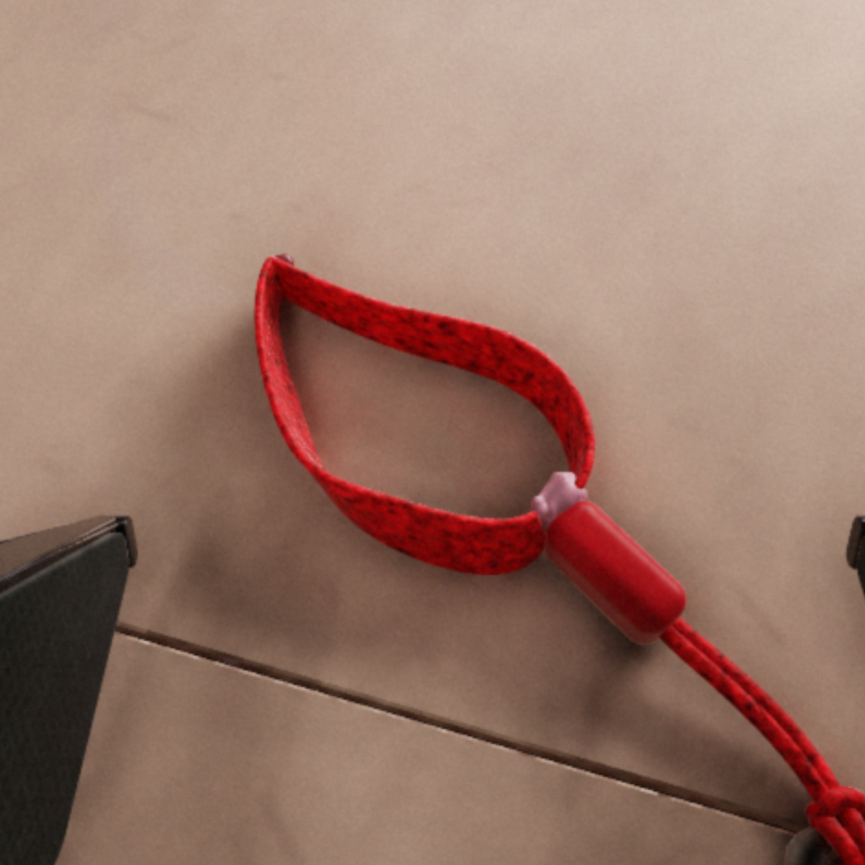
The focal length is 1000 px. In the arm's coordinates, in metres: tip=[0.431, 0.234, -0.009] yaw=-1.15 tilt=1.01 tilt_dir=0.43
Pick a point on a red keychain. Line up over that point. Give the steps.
Red keychain: at (583, 524)
Going straight down, the gripper lands at: (486, 583)
Gap right in the image: about 0.011 m
Gap up in the image: about 0.004 m
Image right, in the arm's axes = (cos(yaw), sin(yaw)) = (cos(-1.15), sin(-1.15)) = (0.408, -0.913)
Image up, in the arm's axes = (-sin(yaw), cos(yaw)) = (0.913, 0.408)
Move = gap right * image right + gap up * image up = 0.011 * (0.408, -0.913) + 0.004 * (0.913, 0.408) = (0.008, -0.008) m
New position = tip + move = (0.431, 0.234) + (0.008, -0.008) = (0.439, 0.226) m
Distance to move = sqrt(0.008^2 + (-0.008)^2) = 0.011 m
Lined up already (within 0.02 m)? 0.011 < 0.02, so yes
